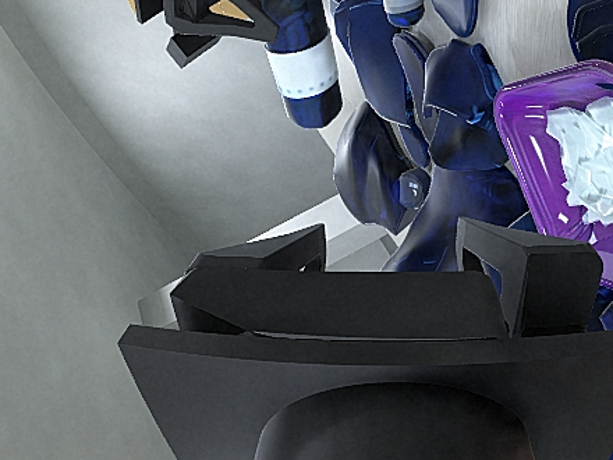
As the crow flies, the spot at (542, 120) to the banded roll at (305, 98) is 9 inches.
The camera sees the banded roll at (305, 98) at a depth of 11 inches.
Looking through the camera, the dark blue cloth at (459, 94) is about 16 inches away.
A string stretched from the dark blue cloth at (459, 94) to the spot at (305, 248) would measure 13 inches.
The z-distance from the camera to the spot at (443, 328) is 3 inches.
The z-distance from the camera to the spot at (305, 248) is 5 inches.
